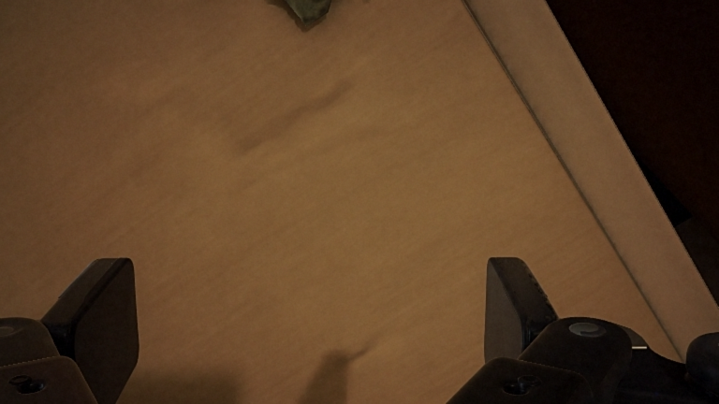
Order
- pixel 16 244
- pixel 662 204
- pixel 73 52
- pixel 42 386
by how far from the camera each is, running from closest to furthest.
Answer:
pixel 42 386
pixel 73 52
pixel 16 244
pixel 662 204

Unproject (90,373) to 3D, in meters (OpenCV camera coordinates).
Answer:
(-0.042, 0.027, 0.133)

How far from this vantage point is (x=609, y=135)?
0.827ft

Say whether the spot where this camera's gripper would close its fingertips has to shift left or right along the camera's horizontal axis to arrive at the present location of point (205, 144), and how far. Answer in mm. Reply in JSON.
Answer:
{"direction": "left", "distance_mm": 36}

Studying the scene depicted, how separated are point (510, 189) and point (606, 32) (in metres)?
0.413

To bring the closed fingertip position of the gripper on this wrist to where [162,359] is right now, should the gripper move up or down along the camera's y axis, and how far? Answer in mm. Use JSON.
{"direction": "down", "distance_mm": 33}

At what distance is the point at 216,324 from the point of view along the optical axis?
0.895ft

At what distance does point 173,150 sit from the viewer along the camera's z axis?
0.249m

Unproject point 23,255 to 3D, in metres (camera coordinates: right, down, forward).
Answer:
(-0.103, 0.016, 0.260)

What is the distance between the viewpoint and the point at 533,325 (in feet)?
0.409

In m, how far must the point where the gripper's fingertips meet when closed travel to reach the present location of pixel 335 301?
0.104

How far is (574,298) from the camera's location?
276mm

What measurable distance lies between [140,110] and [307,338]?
90mm

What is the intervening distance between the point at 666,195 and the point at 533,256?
2.705ft

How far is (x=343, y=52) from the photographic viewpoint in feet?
0.789

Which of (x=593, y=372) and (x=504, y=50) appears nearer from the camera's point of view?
(x=593, y=372)

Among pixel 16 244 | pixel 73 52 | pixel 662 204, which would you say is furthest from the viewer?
pixel 662 204

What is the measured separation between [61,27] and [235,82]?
49mm

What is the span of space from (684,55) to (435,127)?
9.66 inches

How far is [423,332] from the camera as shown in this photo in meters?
0.278

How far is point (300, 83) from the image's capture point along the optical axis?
0.243 m

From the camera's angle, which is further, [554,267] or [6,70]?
[554,267]

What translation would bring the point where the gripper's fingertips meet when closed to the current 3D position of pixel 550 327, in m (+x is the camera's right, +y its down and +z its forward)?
(0.035, -0.001, -0.051)

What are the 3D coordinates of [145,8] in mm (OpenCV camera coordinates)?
(-59, -53, 233)

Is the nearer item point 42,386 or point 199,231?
point 42,386

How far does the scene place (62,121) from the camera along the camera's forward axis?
9.60 inches
